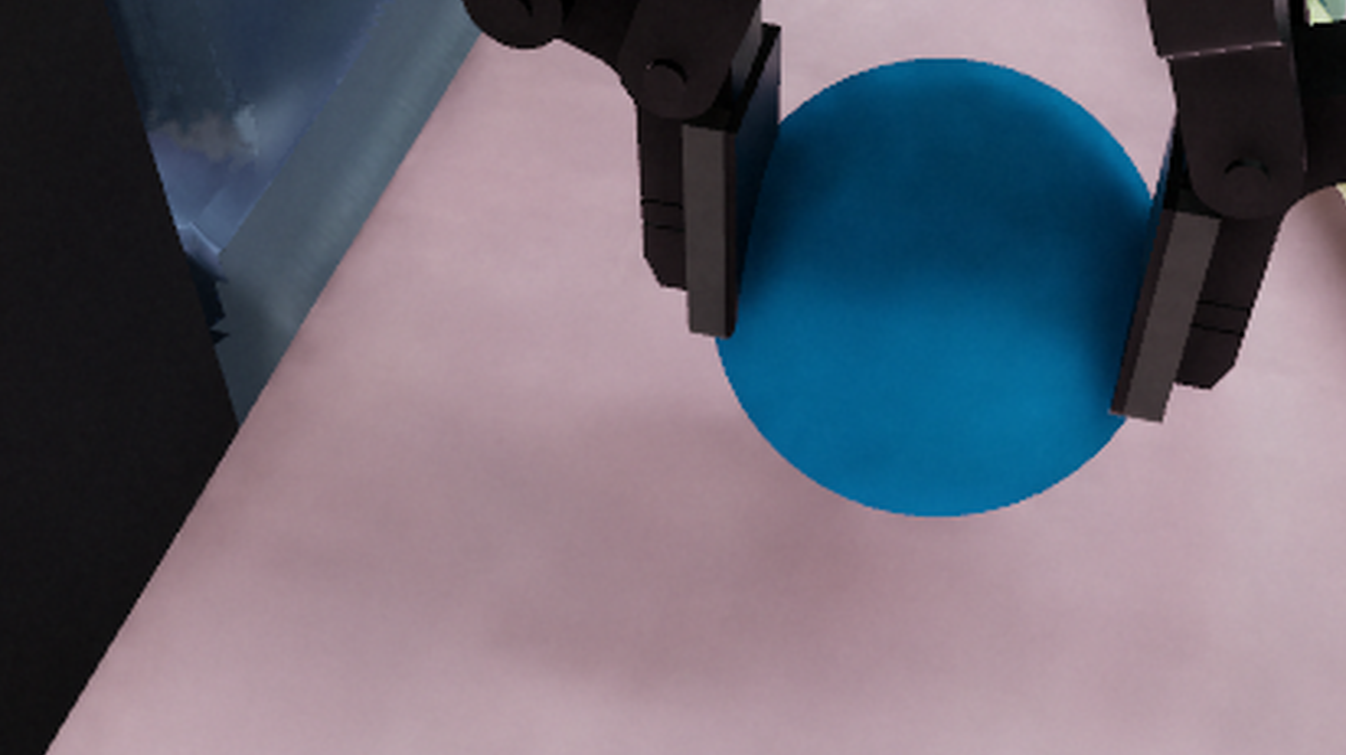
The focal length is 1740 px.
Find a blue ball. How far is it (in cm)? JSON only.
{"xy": [906, 246], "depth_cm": 21.0}
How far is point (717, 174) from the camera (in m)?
0.208
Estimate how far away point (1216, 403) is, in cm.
32.0
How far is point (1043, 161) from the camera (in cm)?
21.5
